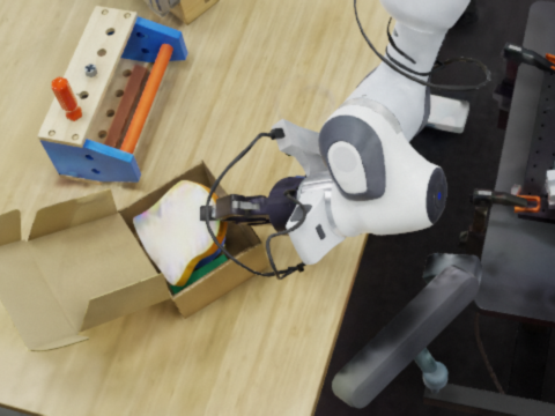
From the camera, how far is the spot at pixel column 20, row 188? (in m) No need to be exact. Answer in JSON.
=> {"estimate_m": 1.7}
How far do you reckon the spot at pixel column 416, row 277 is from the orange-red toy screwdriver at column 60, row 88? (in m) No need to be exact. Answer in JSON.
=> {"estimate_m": 1.2}
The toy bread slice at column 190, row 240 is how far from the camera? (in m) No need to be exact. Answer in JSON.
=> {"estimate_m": 1.6}
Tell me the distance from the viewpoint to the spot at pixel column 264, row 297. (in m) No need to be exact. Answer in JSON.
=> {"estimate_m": 1.6}
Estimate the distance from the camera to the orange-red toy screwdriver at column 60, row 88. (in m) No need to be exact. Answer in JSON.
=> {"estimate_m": 1.6}
